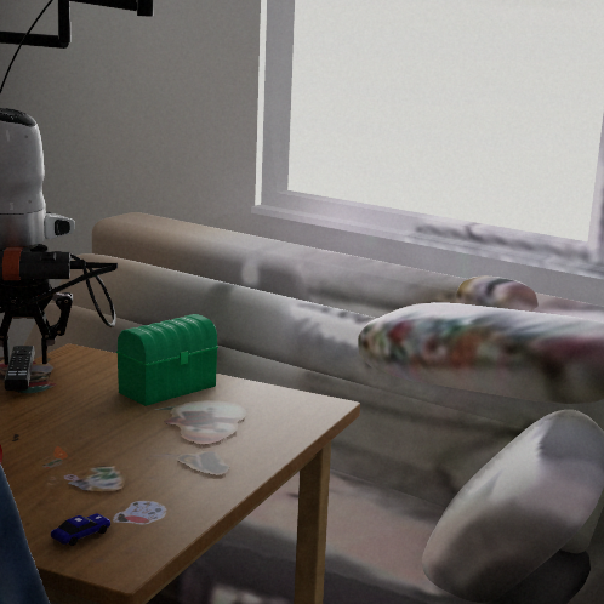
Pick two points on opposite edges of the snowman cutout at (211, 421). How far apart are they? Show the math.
Actual span ≈ 9.3 cm
Edges: (174, 425), (242, 418)
Span in the image = √((242 − 174)² + (425 − 418)²) = 68 px
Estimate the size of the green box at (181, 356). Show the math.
Actual span ≈ 14.4 cm
Edges: (117, 371), (217, 349)
Span in the image = √((217 − 117)² + (371 − 349)²) = 102 px
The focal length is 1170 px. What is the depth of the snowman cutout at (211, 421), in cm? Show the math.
Depth = focal length × actual span / span in the image = 1170 × 9.3 / 68 = 160.0 cm
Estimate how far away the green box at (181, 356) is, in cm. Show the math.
Depth = focal length × actual span / span in the image = 1170 × 14.4 / 102 = 165.2 cm
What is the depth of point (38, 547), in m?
1.231
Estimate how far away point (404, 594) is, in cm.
220.2
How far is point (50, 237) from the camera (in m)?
1.644
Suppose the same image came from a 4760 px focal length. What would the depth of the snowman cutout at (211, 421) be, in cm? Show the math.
Depth = focal length × actual span / span in the image = 4760 × 9.3 / 68 = 651.0 cm
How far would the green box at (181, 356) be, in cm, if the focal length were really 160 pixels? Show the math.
Depth = focal length × actual span / span in the image = 160 × 14.4 / 102 = 22.6 cm
